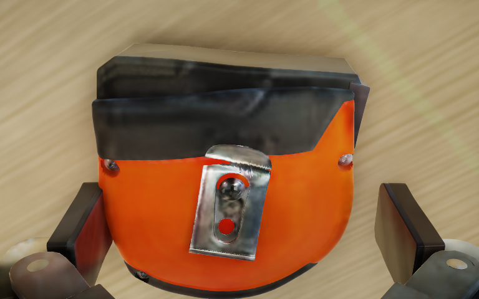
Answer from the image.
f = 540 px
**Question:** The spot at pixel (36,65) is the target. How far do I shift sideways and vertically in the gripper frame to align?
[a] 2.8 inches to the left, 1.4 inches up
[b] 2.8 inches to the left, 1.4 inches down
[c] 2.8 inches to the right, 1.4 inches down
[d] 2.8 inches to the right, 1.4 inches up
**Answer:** [a]

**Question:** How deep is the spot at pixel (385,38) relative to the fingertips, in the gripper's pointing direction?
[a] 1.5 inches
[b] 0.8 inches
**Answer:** [b]

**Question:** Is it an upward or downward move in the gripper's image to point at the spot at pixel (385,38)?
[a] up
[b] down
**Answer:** [a]

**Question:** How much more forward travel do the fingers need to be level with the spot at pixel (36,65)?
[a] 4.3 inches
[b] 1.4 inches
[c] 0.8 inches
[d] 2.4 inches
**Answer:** [c]

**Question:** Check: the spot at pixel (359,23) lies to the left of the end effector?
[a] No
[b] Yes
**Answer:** [a]

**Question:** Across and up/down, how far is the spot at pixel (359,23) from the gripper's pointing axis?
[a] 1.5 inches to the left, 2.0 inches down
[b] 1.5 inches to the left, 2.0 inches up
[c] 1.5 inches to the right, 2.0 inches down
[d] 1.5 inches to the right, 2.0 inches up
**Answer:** [d]

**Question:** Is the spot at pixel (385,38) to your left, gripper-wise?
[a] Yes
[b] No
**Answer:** [b]

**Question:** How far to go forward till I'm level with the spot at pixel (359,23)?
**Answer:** 0.8 inches

